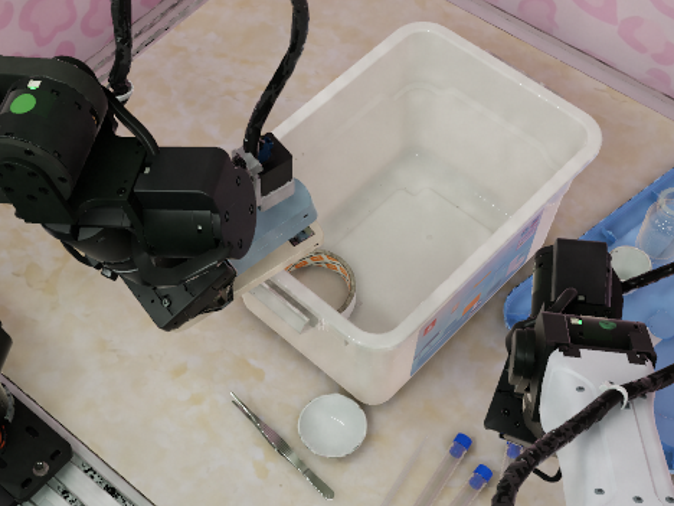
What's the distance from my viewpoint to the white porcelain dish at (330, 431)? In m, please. 1.007
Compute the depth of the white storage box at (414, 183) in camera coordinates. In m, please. 1.174
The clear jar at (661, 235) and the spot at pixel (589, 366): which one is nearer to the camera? spot at pixel (589, 366)
